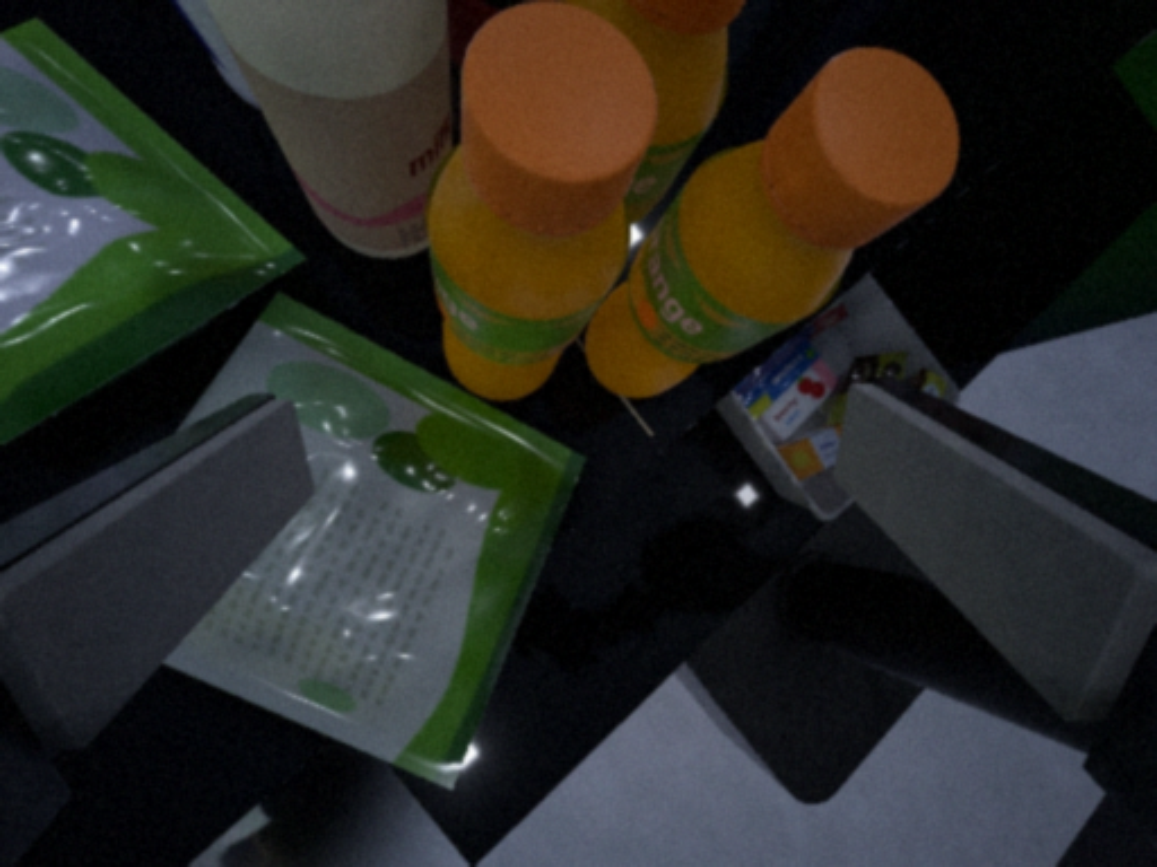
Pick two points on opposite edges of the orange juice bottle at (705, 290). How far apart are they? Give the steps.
Real span ≈ 4.3 cm
Opposite edges: (653, 228), (751, 345)
Span in the image = √((751 - 653)² + (345 - 228)²) = 153 px
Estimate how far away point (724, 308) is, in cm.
13.3
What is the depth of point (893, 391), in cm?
7.9
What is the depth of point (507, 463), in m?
0.21
